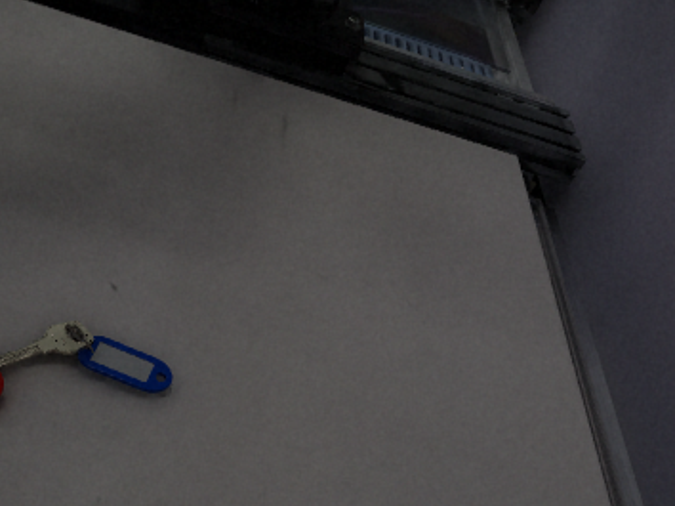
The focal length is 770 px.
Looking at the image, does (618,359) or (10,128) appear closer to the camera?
(10,128)

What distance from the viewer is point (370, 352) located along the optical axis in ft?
1.479

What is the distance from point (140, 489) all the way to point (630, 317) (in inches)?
16.21

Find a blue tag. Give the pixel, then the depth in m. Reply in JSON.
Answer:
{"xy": [132, 371], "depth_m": 0.376}

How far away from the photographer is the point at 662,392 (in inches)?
21.28

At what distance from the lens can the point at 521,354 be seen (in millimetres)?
497

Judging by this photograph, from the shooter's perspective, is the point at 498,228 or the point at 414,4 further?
the point at 414,4

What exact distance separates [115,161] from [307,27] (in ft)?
0.811

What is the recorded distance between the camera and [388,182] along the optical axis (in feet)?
1.926

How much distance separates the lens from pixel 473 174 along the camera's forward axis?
0.638 meters

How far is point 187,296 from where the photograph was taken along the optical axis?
43.1 cm

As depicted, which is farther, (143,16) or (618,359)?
(143,16)

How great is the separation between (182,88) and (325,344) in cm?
24.9

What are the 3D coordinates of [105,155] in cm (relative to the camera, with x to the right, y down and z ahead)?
(-15.0, -6.2, 49.5)

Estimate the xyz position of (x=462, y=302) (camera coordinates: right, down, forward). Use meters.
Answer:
(0.081, 0.033, 0.514)

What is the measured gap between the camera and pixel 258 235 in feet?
1.610

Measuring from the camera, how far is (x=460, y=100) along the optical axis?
29.03 inches

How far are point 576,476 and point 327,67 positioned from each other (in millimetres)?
411
